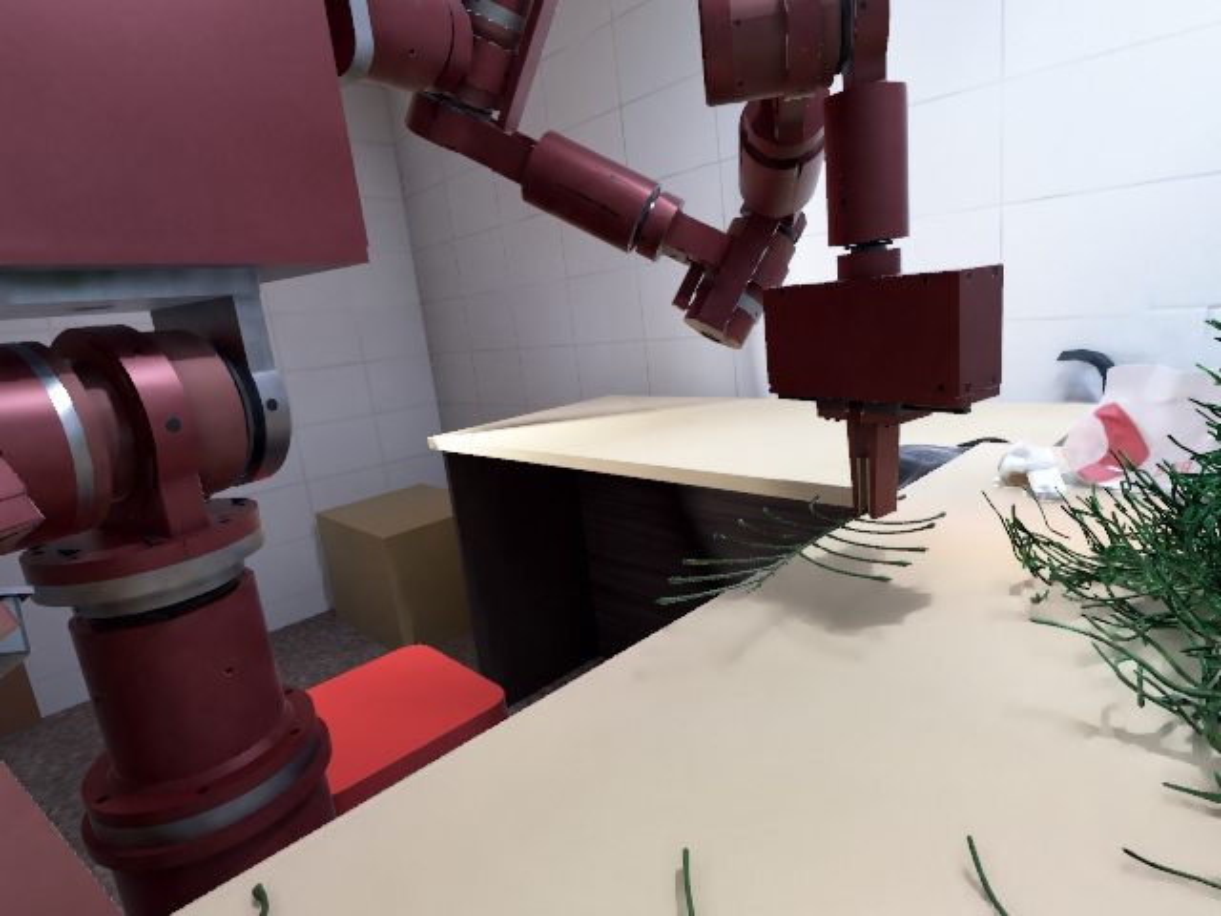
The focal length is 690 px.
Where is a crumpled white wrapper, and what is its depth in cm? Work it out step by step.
Position in the image: (1042, 468)
Endpoints: (1001, 457), (1060, 476)
Size in the image = sqrt((1060 - 1001)^2 + (476 - 457)^2) = 62 px
Real size: about 5.6 cm
Depth = focal length * real size / size in the image = 690 * 5.6 / 62 = 62.3 cm
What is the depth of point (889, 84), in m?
0.38
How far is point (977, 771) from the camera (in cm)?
27.0
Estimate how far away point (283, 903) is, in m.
0.25
